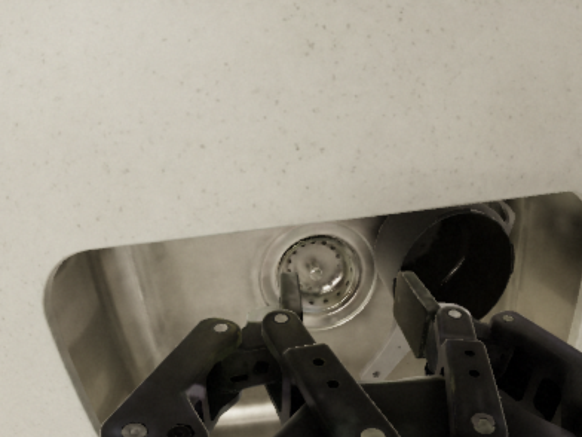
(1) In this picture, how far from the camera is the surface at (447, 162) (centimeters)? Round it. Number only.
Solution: 21
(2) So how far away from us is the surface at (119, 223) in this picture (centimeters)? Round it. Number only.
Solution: 20
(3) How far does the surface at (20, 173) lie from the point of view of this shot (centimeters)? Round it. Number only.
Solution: 18
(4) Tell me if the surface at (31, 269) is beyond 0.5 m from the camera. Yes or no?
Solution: No
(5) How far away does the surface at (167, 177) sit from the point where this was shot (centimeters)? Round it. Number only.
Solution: 19
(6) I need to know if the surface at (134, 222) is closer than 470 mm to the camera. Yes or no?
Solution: Yes
